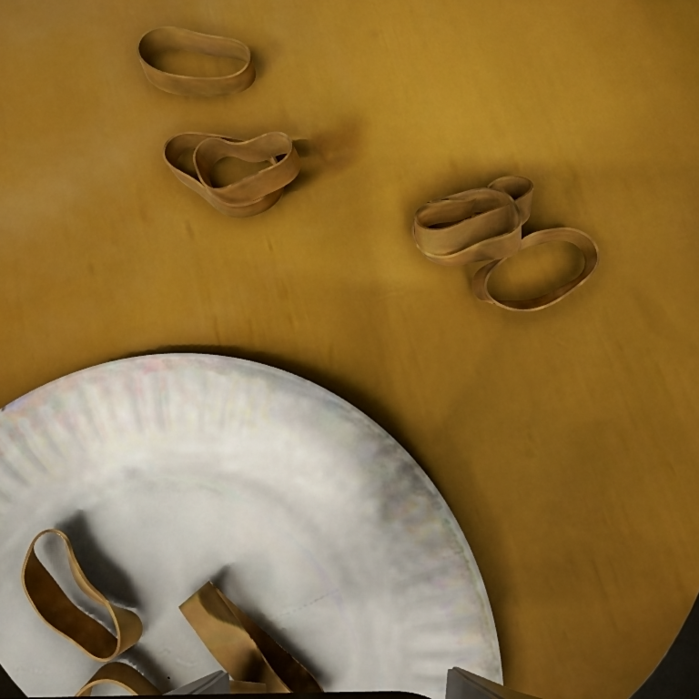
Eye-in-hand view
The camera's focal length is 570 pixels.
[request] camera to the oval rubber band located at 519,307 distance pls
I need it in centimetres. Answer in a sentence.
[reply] The distance between the lens and the oval rubber band located at 519,307 is 22.6 centimetres.
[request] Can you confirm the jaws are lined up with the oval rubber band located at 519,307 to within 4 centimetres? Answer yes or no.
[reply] no
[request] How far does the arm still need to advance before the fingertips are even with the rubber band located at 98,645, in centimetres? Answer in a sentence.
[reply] The forward distance from the fingertips along the gripper's axis to the rubber band located at 98,645 is 4.3 centimetres.
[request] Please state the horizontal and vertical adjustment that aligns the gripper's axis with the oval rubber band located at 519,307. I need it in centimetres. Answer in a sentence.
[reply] The in-plane displacement from the gripper axis to the oval rubber band located at 519,307 amounts to 7.2 centimetres right and 6.7 centimetres up.
